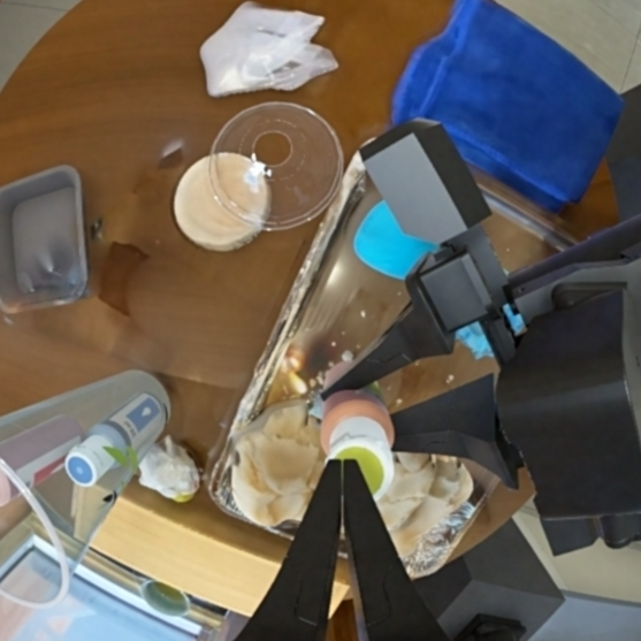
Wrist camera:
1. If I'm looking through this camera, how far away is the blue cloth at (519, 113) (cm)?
25.1 centimeters
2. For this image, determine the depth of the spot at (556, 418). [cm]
7.6 centimeters
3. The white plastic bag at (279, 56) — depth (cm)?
25.2 centimeters
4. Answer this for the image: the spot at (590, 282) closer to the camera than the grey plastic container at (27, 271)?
yes
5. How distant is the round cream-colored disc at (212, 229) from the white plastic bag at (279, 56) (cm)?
13.2 centimeters
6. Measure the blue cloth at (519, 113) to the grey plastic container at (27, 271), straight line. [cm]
40.5 centimeters
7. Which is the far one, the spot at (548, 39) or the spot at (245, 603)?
the spot at (245, 603)
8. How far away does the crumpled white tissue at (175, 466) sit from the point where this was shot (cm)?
28.4 centimeters
